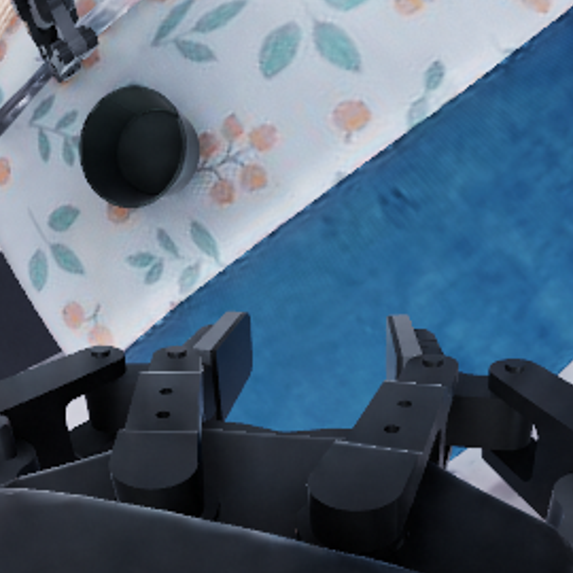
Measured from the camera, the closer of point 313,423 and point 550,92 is point 550,92.
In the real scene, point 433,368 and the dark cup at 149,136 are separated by 28.5 centimetres, point to point.
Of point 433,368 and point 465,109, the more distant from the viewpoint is point 465,109.
